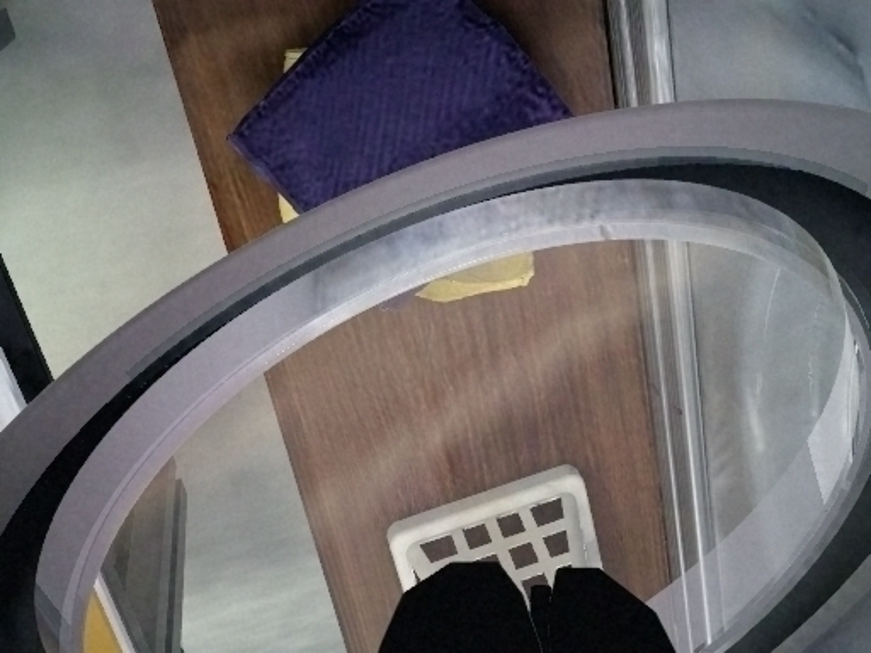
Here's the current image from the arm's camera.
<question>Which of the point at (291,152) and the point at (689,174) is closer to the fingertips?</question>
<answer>the point at (689,174)</answer>
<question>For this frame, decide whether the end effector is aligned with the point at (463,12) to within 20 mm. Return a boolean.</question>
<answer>false</answer>
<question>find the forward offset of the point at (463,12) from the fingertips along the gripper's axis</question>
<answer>~300 mm</answer>
